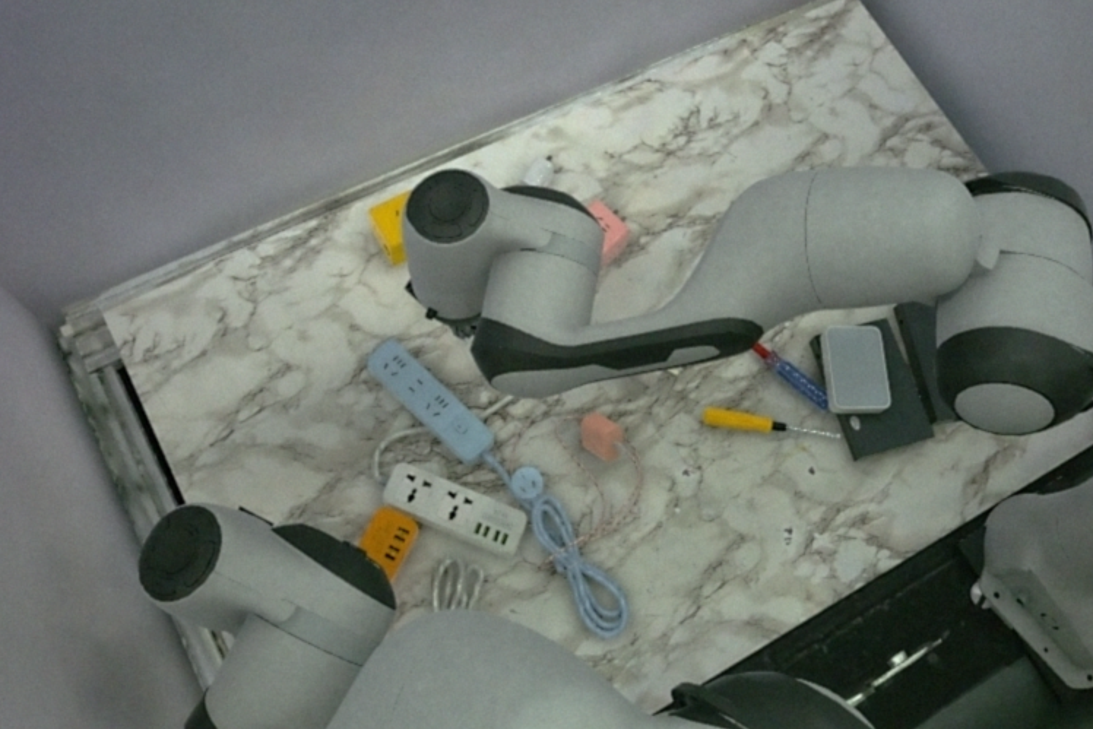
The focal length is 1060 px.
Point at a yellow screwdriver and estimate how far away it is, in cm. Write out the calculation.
Pixel: (735, 421)
Opposite edges: (703, 414), (840, 437)
Apparent span = sqrt((840 - 703)^2 + (437 - 414)^2) = 139 px
Actual span: about 17.0 cm
Distance = focal length * actual span / apparent span = 1060 * 17.0 / 139 = 129.6 cm
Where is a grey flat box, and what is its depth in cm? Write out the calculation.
Pixel: (849, 382)
Opposite edges: (849, 325), (860, 413)
Apparent span = sqrt((860 - 849)^2 + (413 - 325)^2) = 89 px
Actual span: about 10.8 cm
Distance = focal length * actual span / apparent span = 1060 * 10.8 / 89 = 128.6 cm
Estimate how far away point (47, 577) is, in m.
0.86
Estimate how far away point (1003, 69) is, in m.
1.40
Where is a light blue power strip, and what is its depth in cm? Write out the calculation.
Pixel: (404, 367)
Opposite edges: (376, 350), (494, 462)
Apparent span = sqrt((494 - 376)^2 + (462 - 350)^2) = 163 px
Actual span: about 19.1 cm
Distance = focal length * actual span / apparent span = 1060 * 19.1 / 163 = 124.2 cm
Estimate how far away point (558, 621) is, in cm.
117.2
